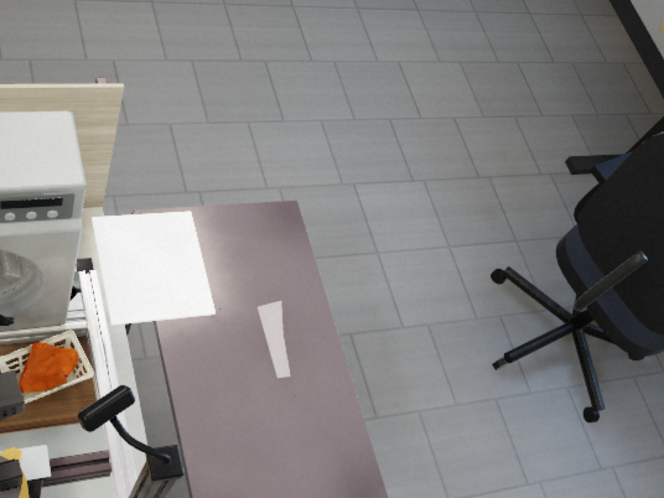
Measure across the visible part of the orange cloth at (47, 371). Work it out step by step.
Real size: about 8.7 cm
Opposite edges: (44, 390), (53, 345)
Apparent size = sqrt((53 - 44)^2 + (390 - 345)^2) = 46 px
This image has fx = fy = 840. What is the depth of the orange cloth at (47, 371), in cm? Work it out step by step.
Depth = focal length * real size / apparent size = 840 * 8.7 / 46 = 158.9 cm
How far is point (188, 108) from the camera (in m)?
3.137
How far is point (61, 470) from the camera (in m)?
1.493
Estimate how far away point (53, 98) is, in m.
1.590
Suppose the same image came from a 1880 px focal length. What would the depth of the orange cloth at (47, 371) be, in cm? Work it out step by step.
Depth = focal length * real size / apparent size = 1880 * 8.7 / 46 = 355.6 cm
